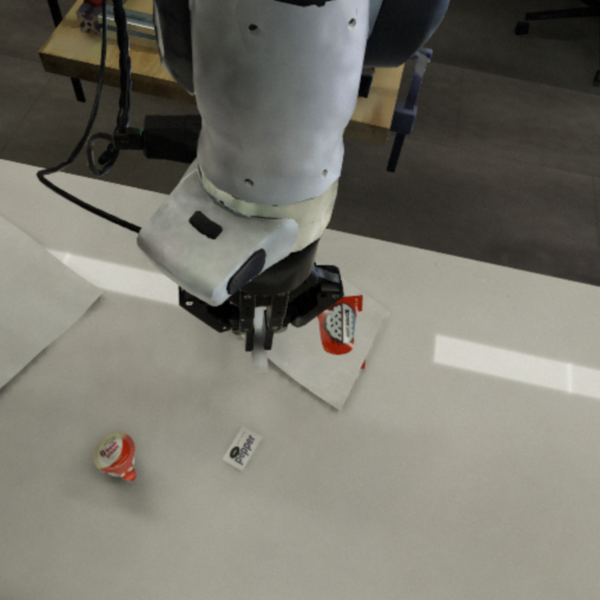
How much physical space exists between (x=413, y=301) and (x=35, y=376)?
38.0 cm

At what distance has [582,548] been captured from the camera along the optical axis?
0.525m

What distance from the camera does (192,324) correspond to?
1.989ft

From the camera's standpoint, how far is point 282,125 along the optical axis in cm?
29.2

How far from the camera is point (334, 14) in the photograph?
257 mm

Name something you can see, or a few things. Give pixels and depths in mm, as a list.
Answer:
- white paper napkin (334, 374): 586 mm
- pepper packet (248, 441): 546 mm

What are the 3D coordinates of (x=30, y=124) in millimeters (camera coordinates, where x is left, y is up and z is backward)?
(857, 558, -1913)

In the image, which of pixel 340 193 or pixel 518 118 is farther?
pixel 518 118

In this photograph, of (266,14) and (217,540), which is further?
(217,540)

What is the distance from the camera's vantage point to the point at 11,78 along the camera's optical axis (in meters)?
2.019

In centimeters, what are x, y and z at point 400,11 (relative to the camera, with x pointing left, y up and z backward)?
(-5.8, 16.8, -35.1)

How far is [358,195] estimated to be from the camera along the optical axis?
187.4 centimetres

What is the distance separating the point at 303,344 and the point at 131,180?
138.6 centimetres

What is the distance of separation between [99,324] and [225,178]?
0.319m

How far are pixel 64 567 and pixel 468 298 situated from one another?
1.495ft

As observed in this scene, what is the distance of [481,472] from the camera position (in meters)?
0.552

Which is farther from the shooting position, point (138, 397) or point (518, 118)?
point (518, 118)

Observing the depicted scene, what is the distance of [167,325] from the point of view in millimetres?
603
